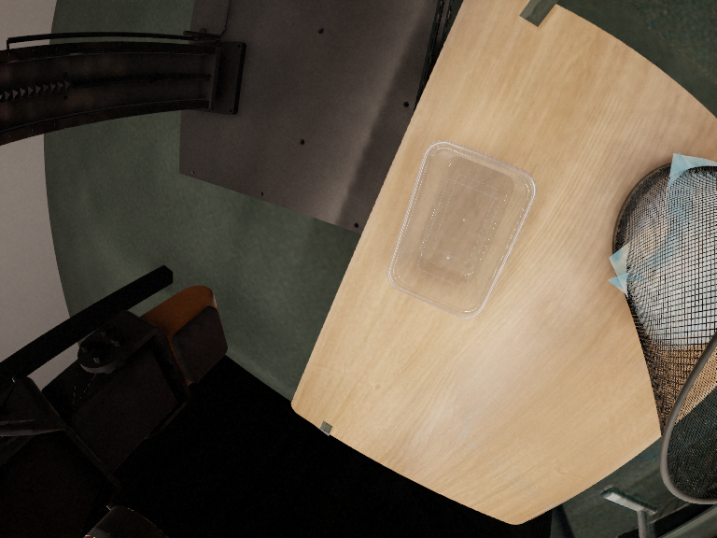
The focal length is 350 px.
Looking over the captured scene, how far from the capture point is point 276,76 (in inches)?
24.42

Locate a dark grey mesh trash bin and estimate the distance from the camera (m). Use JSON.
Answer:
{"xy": [676, 406], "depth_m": 0.111}

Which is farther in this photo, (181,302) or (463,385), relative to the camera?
(463,385)

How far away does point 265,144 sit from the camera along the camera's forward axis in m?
0.696

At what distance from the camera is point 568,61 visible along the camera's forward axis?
26.9cm

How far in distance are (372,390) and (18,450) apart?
55.2 cm

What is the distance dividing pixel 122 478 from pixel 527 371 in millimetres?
1461

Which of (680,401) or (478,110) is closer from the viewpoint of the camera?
(680,401)

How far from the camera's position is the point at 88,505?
0.063m

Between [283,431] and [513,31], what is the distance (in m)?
1.649

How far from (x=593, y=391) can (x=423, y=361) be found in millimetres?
265

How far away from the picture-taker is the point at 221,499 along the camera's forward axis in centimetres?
111.0

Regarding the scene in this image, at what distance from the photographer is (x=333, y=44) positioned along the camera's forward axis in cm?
55.1

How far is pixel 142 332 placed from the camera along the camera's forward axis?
8.8cm

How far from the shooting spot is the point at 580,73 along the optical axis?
0.269m

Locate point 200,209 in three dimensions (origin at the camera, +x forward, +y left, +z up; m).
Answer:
(1.421, 0.706, 0.265)

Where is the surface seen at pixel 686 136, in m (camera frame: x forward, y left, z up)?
(0.237, -0.359, 0.144)

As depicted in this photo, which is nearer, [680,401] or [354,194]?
[680,401]
